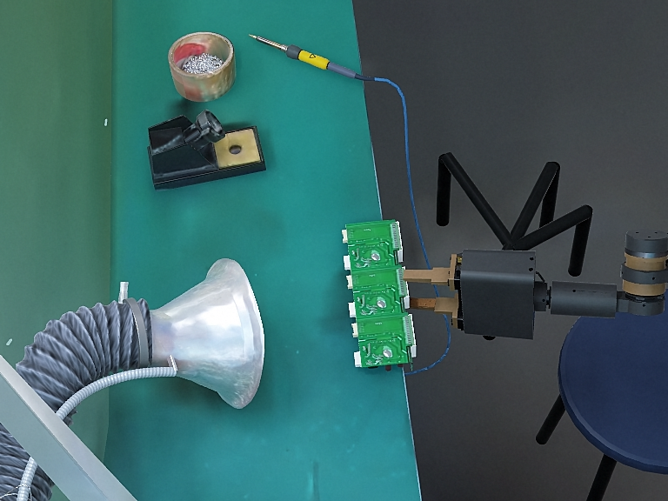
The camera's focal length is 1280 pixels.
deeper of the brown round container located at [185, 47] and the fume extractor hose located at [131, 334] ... brown round container
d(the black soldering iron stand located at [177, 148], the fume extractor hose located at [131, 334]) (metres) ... 0.36
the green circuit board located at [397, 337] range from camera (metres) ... 1.55
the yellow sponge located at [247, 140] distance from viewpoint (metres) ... 1.74
